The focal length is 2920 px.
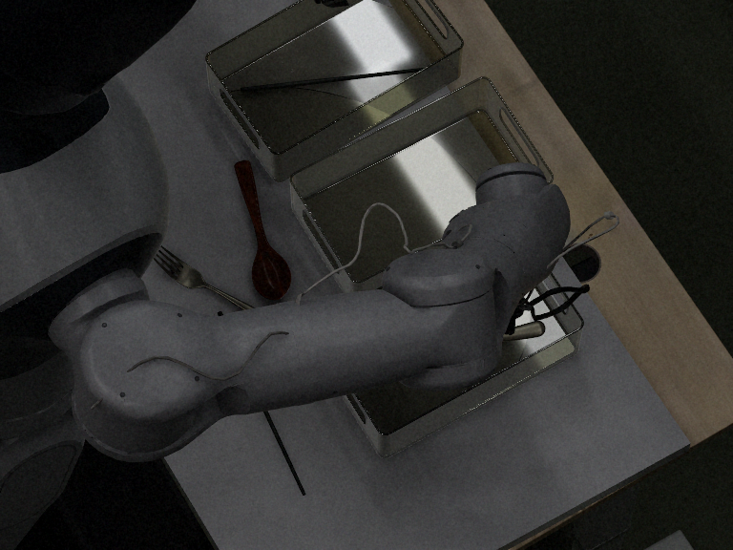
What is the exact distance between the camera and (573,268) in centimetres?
393.5

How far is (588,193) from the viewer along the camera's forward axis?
3.329 meters

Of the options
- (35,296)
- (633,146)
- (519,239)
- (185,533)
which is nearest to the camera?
(35,296)

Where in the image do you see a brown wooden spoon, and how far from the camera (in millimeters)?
(268, 280), 3261 millimeters

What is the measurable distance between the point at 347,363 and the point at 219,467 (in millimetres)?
620

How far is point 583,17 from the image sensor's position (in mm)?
4133

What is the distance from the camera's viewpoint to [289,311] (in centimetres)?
258.6

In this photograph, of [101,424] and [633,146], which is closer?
[101,424]

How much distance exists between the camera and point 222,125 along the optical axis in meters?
3.341

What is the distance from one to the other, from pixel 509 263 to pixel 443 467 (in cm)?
49.6

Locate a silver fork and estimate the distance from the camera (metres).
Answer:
(188, 277), 3.263 metres

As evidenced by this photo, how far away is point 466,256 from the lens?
2656mm

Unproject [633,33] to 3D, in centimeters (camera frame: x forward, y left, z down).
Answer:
(412.0, -37.6, -34.0)

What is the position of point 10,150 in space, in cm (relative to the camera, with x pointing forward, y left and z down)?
(248.2, 30.3, -10.6)

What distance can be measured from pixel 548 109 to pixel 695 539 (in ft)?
2.369

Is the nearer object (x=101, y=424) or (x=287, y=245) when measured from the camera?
(x=101, y=424)

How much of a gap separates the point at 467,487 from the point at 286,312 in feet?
2.088

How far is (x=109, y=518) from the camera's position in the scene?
3592 millimetres

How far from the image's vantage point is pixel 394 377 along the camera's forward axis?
261.5cm
